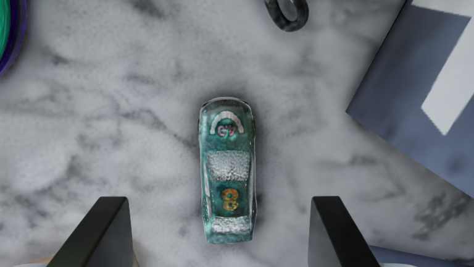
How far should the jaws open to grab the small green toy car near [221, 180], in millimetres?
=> around 25 mm
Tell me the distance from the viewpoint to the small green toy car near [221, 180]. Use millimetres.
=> around 170 mm
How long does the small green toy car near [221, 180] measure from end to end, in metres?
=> around 0.070 m
